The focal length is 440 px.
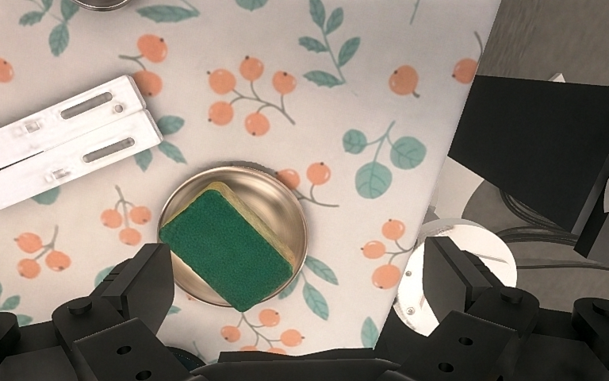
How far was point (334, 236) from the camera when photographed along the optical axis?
1.347ft

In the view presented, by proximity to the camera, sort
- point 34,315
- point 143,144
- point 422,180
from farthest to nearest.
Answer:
point 34,315 → point 422,180 → point 143,144

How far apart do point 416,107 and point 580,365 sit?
0.305 metres

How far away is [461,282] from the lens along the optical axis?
0.372 feet

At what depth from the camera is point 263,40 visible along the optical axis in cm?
35.9

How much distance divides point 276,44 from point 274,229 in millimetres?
163

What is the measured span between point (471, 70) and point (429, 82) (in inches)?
1.45

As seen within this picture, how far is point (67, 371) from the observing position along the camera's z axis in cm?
9.9

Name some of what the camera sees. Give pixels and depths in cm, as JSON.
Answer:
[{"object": "round metal plate", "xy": [250, 186], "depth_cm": 39.0}, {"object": "white folding laptop stand", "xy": [88, 138], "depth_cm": 36.0}, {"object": "green sponge", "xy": [243, 258], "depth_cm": 37.9}]

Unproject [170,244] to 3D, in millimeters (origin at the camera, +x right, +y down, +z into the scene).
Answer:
(-114, 46, 373)

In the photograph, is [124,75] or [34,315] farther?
[34,315]

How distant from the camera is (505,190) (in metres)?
0.547

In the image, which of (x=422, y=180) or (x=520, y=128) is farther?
(x=520, y=128)

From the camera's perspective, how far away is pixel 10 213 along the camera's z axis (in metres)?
0.396

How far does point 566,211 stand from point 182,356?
0.406 metres

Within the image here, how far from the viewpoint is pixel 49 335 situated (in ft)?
0.329

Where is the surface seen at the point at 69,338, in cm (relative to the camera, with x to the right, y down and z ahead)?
(-4.9, 3.1, 9.1)

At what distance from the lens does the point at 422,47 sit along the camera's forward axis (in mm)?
364
